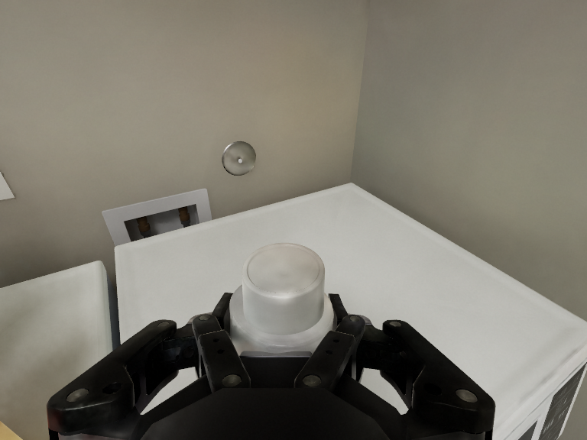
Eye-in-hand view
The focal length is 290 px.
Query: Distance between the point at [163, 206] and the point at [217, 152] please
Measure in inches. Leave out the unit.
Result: 8.5
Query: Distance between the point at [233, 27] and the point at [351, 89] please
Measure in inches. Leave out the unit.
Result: 17.1
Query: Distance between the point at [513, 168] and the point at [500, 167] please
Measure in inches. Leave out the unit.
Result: 1.1
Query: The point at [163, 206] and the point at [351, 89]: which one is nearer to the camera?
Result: point at [163, 206]
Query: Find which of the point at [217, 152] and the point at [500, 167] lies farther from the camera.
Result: point at [217, 152]
